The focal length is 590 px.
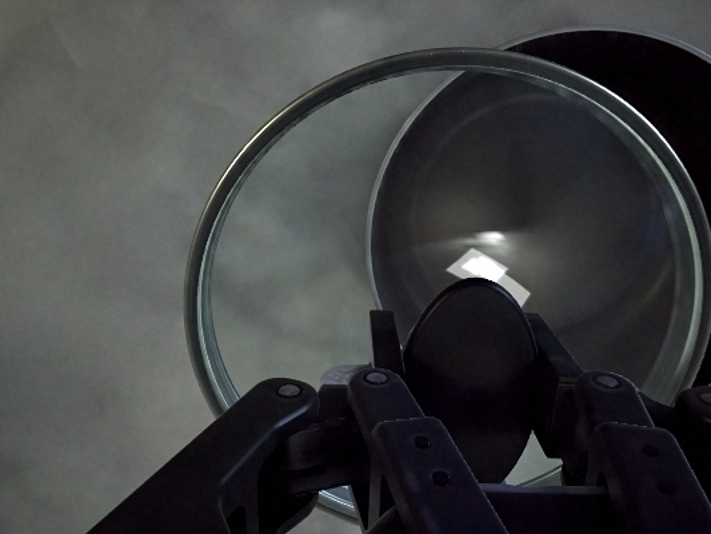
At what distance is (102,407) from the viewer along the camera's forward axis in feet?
1.158

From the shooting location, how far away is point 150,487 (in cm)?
8.9

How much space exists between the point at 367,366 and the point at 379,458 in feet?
0.143

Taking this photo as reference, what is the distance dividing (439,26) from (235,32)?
104mm

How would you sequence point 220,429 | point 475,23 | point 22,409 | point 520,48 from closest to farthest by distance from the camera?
point 220,429, point 520,48, point 475,23, point 22,409

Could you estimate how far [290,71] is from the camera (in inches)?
12.04

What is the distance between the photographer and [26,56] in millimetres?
313

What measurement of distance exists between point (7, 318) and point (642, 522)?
362mm

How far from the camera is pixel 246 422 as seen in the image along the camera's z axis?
0.351 ft

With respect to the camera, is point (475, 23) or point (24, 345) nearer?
point (475, 23)

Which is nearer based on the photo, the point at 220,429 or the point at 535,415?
the point at 220,429

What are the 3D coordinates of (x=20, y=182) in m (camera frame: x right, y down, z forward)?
(-0.190, -0.048, 0.328)

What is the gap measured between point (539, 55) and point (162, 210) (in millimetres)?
209

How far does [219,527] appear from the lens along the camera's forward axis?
0.082 m

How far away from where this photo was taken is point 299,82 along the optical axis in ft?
1.006

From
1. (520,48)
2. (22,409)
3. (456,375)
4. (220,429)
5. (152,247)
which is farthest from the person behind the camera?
(22,409)

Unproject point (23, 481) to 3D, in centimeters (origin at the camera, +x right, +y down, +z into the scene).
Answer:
(-21.1, 13.6, 36.8)

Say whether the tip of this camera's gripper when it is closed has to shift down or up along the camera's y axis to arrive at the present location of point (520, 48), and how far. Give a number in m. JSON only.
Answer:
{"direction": "up", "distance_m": 0.109}

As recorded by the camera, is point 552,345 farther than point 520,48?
No

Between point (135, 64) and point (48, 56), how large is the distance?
0.049 meters

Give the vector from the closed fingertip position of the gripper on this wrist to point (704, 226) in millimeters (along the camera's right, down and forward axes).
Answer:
(76, -34, 8)

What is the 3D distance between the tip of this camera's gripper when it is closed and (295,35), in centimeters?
20.0

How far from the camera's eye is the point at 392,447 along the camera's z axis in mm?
94

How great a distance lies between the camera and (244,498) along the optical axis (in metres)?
0.099

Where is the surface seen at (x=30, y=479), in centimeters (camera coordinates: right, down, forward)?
(-20.7, 13.5, 36.7)

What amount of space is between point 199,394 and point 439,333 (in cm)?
24.1

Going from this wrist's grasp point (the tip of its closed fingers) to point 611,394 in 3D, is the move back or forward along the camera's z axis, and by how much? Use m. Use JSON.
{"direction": "back", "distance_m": 0.052}
